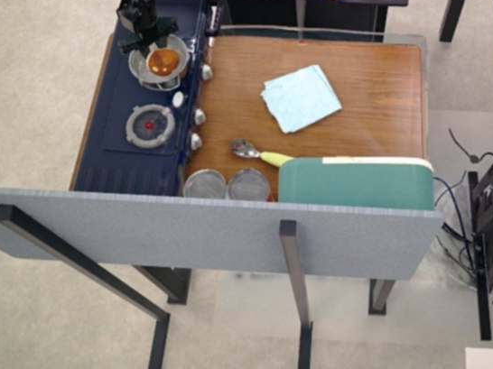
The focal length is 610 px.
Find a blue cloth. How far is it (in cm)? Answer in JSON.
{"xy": [298, 96], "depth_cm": 110.6}
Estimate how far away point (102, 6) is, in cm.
203.9
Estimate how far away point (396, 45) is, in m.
1.16
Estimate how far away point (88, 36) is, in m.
1.98
